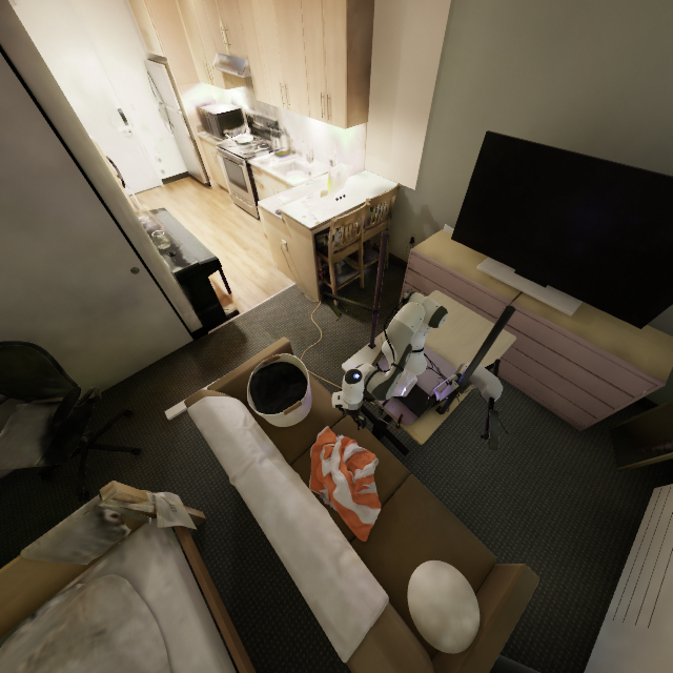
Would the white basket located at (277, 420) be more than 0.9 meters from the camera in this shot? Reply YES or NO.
YES.
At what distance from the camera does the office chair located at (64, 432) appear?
1.88 meters from the camera.
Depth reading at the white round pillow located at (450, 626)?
It's roughly 1.15 meters from the lens.
